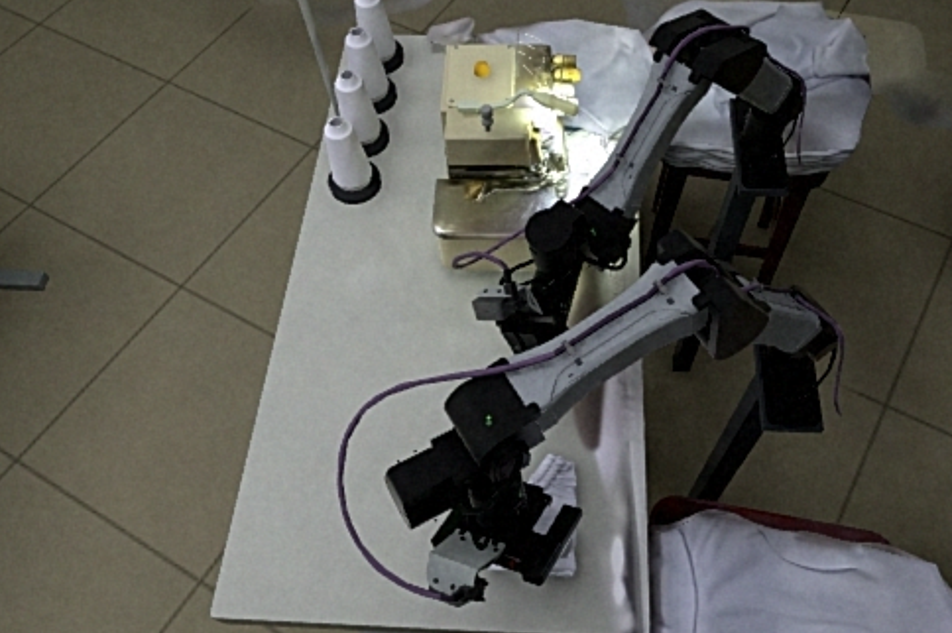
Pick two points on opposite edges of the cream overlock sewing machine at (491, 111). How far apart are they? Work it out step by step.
True span ≈ 18.8 cm
Opposite edges: (441, 111), (578, 111)
Apparent span = 578 - 441 = 137 px
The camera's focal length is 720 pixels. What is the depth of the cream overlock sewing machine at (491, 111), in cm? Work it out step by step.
Depth = focal length × true span / apparent span = 720 × 18.8 / 137 = 98.8 cm
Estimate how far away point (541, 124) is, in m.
0.966
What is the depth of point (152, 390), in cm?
186.9
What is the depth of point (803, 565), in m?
0.968
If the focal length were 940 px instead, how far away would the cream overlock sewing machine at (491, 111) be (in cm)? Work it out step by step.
Depth = focal length × true span / apparent span = 940 × 18.8 / 137 = 129.0 cm
